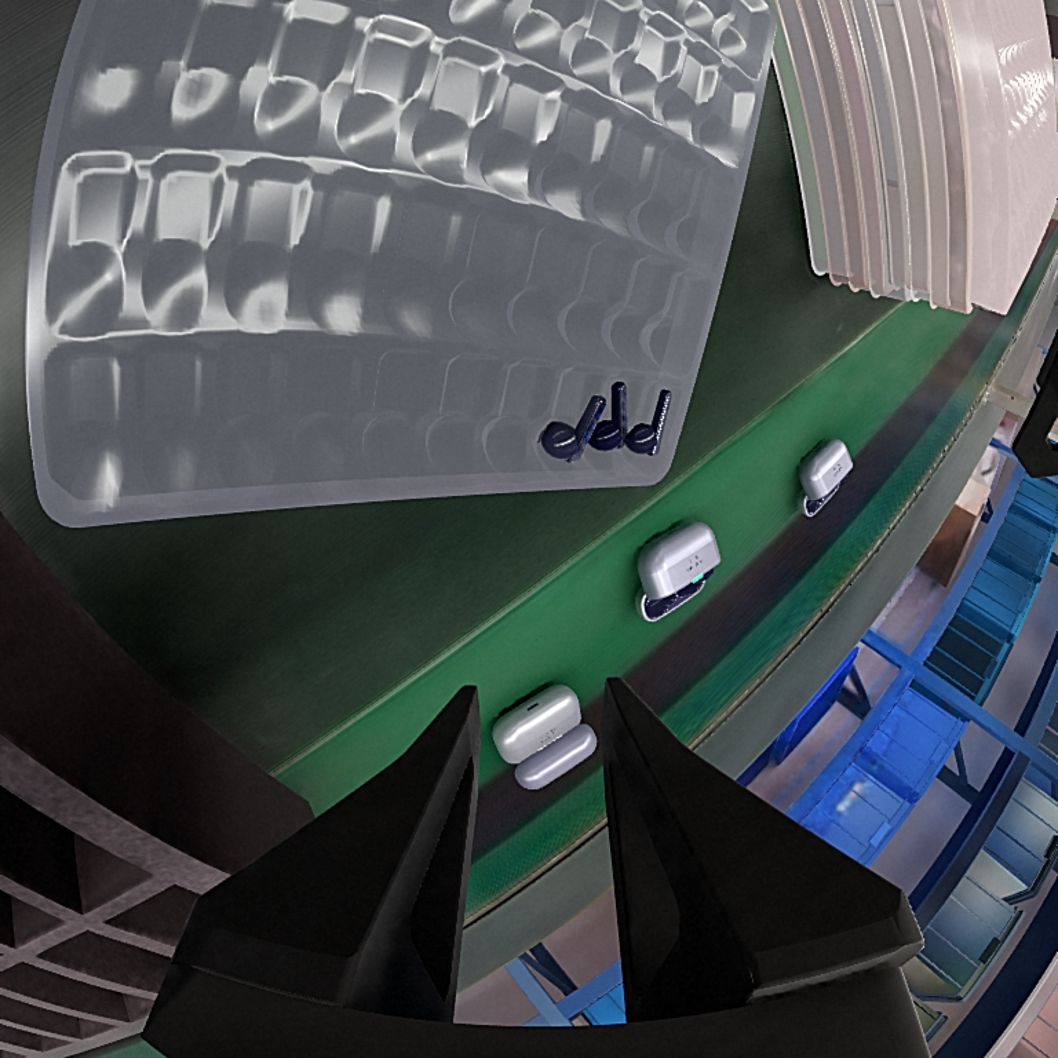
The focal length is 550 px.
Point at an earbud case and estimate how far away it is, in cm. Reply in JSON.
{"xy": [682, 562], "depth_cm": 31.3}
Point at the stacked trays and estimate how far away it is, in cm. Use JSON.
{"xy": [947, 108], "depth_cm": 14.4}
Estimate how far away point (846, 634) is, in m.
0.840
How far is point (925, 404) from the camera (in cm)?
58.0
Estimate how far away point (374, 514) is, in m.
0.204
